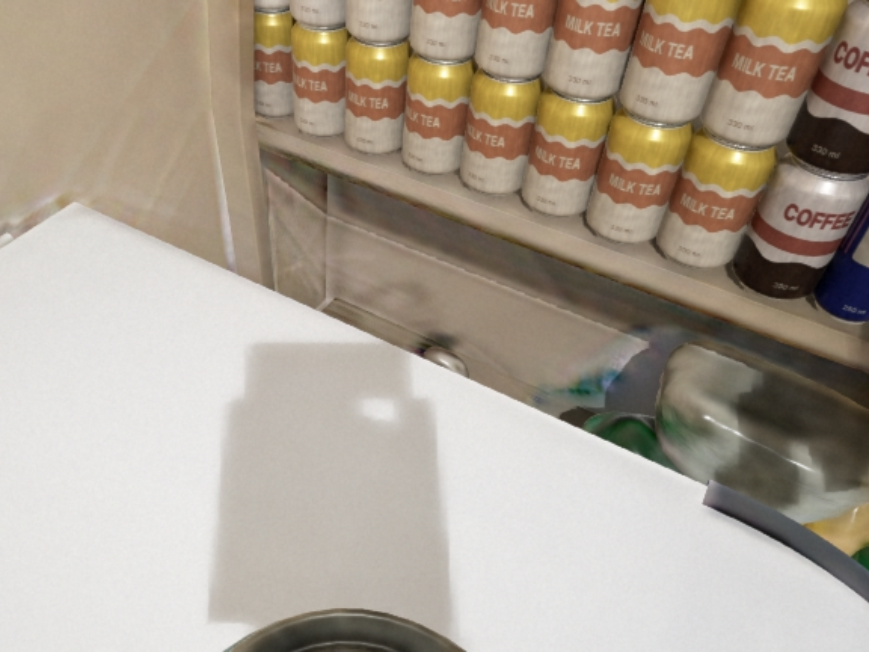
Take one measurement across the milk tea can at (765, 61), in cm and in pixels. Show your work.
Actual size ≈ 6.4 cm
Edges: (726, 43), (811, 82)
Apparent size = √((811 - 726)² + (82 - 43)²) = 94 px
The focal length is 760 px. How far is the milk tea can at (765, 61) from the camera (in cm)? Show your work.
Distance from the camera = focal length · actual size / apparent size = 760 · 6.4 / 94 = 51.7 cm
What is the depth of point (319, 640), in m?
0.12
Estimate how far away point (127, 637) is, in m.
0.38
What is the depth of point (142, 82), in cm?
73.9
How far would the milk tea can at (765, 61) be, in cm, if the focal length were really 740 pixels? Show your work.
Distance from the camera = focal length · actual size / apparent size = 740 · 6.4 / 94 = 50.4 cm
